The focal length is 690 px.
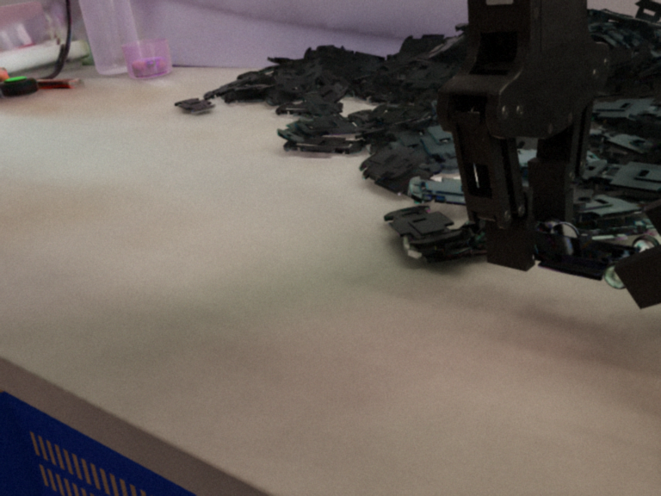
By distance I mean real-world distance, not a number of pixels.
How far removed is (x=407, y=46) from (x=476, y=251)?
1.391 ft

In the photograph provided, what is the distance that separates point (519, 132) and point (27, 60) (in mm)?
1032

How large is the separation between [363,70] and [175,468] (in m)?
0.580

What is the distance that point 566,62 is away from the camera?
25.2 cm

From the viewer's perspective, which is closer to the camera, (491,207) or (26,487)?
(491,207)

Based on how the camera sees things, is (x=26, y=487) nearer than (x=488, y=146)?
No

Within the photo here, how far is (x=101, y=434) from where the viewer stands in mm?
284

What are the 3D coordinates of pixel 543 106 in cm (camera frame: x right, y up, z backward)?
(7.6, 5.1, -24.5)

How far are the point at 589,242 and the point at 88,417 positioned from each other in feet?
0.709

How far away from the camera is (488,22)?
9.40 inches

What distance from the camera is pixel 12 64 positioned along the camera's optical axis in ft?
3.474

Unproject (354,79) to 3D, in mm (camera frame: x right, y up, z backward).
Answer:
(25, 181, -738)

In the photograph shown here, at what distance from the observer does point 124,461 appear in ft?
2.454

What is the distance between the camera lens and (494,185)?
0.242 m

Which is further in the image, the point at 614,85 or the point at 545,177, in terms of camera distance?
the point at 614,85

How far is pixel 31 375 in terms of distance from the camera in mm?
304

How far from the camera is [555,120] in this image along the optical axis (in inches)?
10.02
